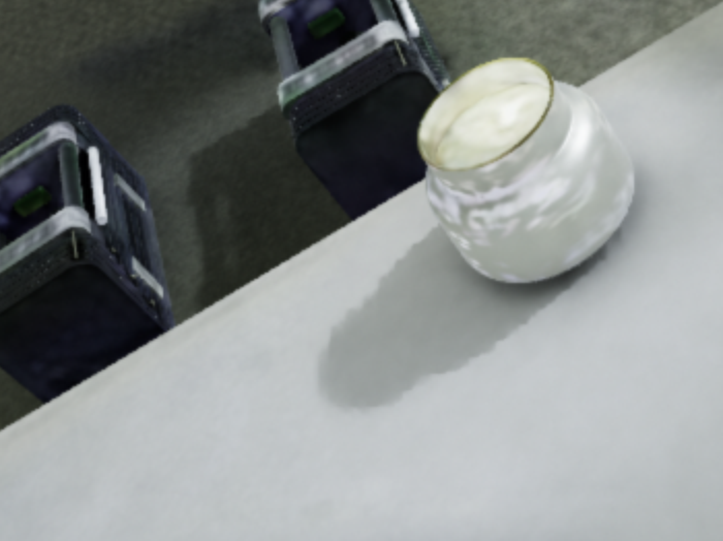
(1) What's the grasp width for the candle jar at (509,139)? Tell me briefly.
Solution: Width-wise, the candle jar at (509,139) comes in at 76 millimeters.
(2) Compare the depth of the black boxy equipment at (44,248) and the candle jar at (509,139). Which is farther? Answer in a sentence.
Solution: Ranking the black boxy equipment at (44,248) and the candle jar at (509,139) by depth, the farther comes out as the black boxy equipment.
